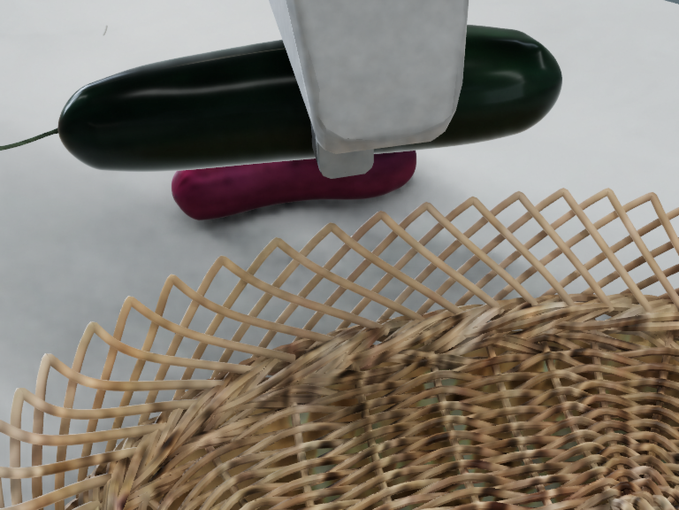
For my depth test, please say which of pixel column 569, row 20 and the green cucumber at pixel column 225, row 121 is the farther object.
Pixel column 569, row 20

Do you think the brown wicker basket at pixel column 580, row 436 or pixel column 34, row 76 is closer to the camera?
The brown wicker basket at pixel column 580, row 436

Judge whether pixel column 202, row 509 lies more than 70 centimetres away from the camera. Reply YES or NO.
NO

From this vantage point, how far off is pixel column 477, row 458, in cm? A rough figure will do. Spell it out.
Forty-five centimetres

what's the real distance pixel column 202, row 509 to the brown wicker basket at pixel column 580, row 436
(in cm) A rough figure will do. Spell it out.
Thirteen centimetres

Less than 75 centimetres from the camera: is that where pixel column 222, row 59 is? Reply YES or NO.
YES

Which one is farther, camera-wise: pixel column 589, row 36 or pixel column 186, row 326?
Pixel column 589, row 36

